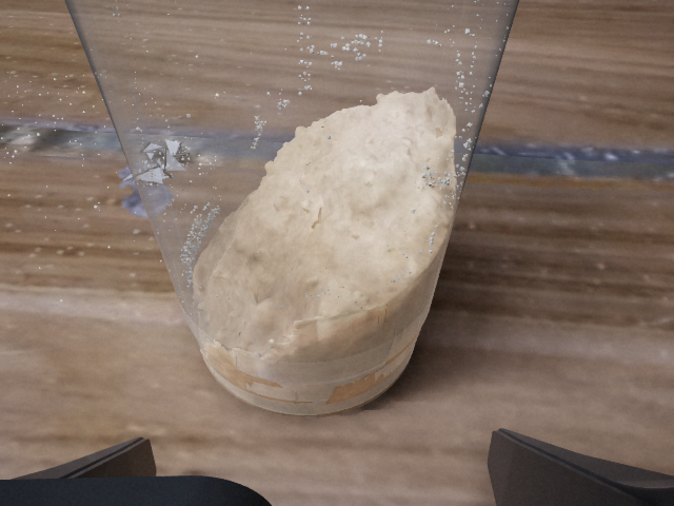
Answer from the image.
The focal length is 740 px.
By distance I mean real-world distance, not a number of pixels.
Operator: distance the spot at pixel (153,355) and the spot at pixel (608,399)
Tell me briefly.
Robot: About 12.1 cm.
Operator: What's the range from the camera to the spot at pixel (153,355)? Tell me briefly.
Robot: 20.1 cm, roughly.
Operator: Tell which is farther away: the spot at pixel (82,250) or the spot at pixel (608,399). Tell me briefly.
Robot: The spot at pixel (82,250).
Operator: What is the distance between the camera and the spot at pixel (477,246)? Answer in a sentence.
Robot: I'd say 23.2 cm.
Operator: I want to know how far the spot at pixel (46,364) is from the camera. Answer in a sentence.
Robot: I'd estimate 19.9 cm.
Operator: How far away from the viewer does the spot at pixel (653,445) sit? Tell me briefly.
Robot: Around 18.2 cm.
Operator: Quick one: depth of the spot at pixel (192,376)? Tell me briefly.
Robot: 19.6 cm from the camera.
